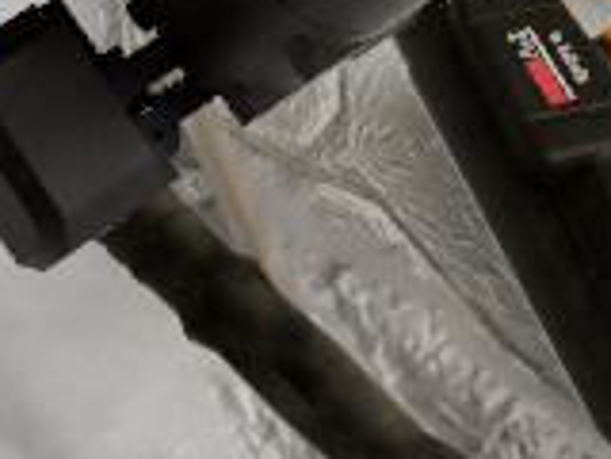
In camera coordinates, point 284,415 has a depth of 2.12 m.
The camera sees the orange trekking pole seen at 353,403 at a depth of 2.11 m.
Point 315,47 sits 1.99 m from the camera.
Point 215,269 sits 2.13 m from the camera.
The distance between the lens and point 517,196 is 2.31 m.
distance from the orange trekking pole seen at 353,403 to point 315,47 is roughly 0.15 m
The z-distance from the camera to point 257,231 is 2.32 m.
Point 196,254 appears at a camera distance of 2.13 m.
